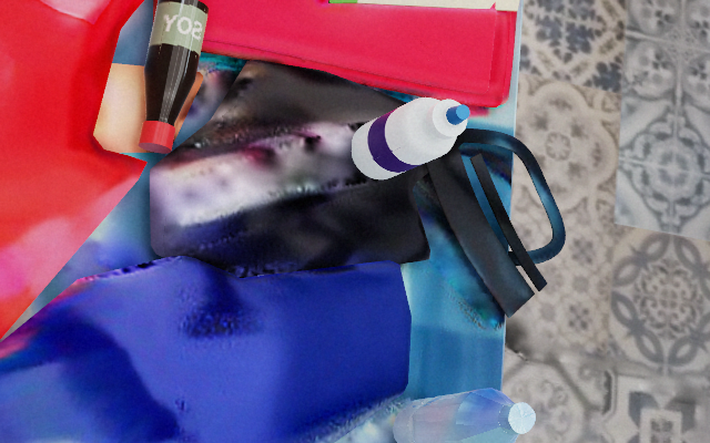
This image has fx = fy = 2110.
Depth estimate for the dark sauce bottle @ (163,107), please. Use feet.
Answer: about 6.6 ft
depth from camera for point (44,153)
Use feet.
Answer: about 6.3 ft
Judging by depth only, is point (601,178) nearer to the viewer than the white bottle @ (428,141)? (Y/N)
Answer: N
